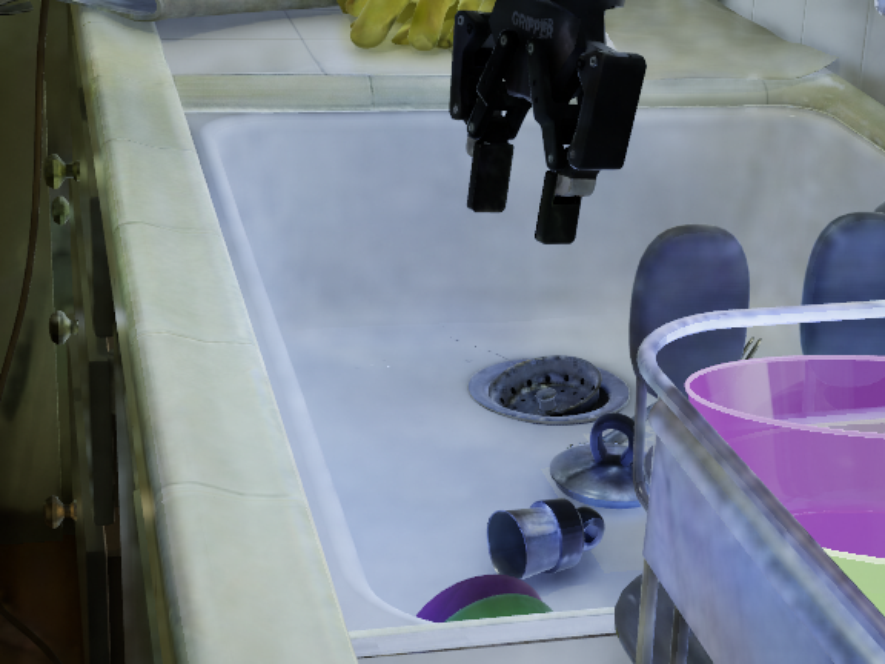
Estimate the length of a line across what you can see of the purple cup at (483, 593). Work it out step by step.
Physical size ≈ 5.2 cm
Edges: (422, 607), (528, 584)
Size in the image = √((528 - 422)² + (607 - 584)²) = 108 px
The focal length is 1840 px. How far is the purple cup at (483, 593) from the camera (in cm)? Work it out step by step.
Depth = focal length × physical size / size in the image = 1840 × 5.2 / 108 = 88.6 cm
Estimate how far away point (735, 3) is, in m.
1.634
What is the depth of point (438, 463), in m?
1.157
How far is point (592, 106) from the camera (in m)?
0.897
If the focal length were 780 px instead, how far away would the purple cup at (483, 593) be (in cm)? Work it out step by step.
Depth = focal length × physical size / size in the image = 780 × 5.2 / 108 = 37.6 cm
